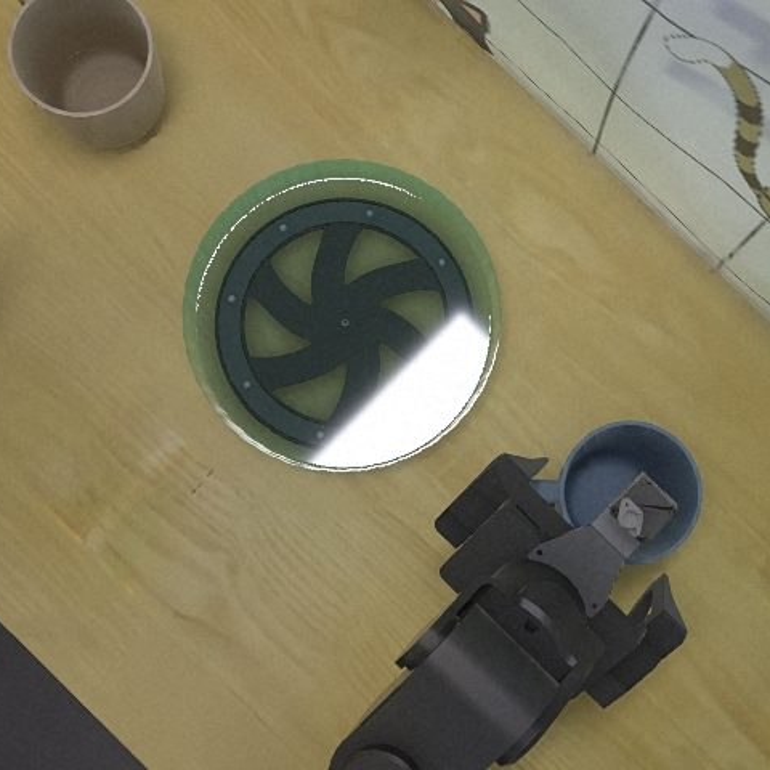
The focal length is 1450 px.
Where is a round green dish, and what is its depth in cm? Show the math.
Position in the image: (313, 323)
Edge pixels: (182, 315), (502, 315)
Size in the image = 502 − 182 = 320 px
Actual size ≈ 21.1 cm
Distance from the camera = focal length × actual size / size in the image = 1450 × 21.1 / 320 = 95.6 cm
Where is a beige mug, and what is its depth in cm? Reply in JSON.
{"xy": [105, 81], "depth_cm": 98.8}
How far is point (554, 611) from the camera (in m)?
0.72
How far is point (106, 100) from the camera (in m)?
0.99
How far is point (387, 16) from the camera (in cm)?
101.5
